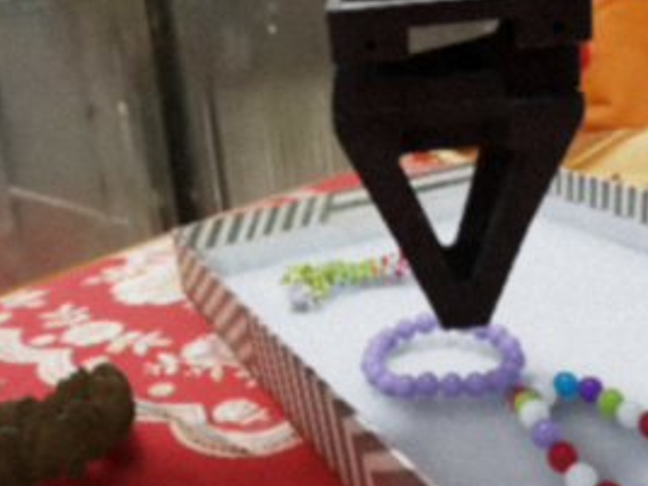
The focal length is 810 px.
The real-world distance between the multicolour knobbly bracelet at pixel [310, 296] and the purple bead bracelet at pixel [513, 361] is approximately 5.2 inches.
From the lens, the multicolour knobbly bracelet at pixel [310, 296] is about 17.0 inches away.
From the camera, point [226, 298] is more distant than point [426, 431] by 2.7 inches.
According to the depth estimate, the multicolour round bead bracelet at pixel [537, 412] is 10.7 inches from the camera.
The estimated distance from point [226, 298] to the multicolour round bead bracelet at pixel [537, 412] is 6.2 inches.
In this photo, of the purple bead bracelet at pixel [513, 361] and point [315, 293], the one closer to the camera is the purple bead bracelet at pixel [513, 361].
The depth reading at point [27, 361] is 16.6 inches.
